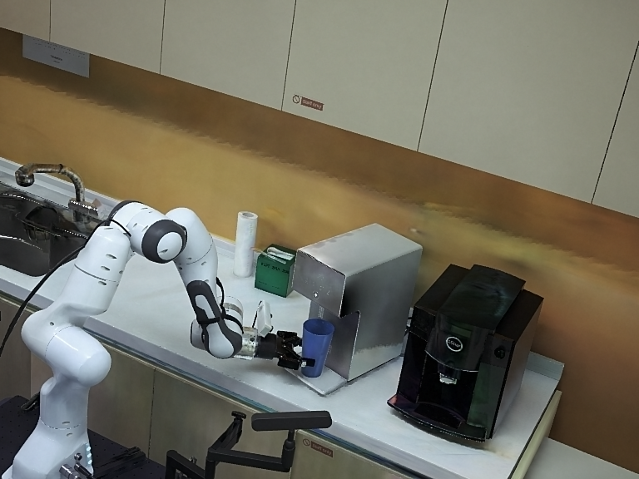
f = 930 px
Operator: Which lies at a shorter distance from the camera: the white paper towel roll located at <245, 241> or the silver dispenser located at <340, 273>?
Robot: The silver dispenser sits closer.
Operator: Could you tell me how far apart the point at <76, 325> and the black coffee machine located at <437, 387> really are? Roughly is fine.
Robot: About 1.0 meters apart.
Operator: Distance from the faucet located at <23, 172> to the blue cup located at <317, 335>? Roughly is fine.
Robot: Estimated: 1.2 meters.
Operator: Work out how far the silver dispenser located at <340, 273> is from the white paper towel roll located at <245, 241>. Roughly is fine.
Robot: Approximately 0.7 meters.
